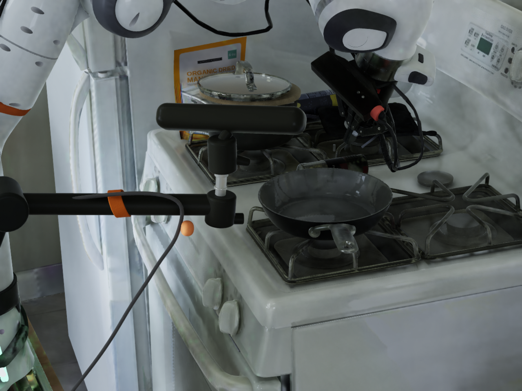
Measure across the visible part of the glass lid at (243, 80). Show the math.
Actual size ≈ 16.3 cm
Opposite edges: (197, 80), (288, 80)
Size in pixels = 288 − 197 = 91 px
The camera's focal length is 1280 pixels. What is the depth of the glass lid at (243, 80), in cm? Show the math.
Distance = focal length × actual size ÷ size in pixels = 1280 × 16.3 ÷ 91 = 229.3 cm
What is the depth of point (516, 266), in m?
1.89
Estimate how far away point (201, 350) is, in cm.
196.8
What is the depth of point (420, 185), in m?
2.20
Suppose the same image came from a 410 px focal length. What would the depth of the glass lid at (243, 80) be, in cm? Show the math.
Distance = focal length × actual size ÷ size in pixels = 410 × 16.3 ÷ 91 = 73.4 cm
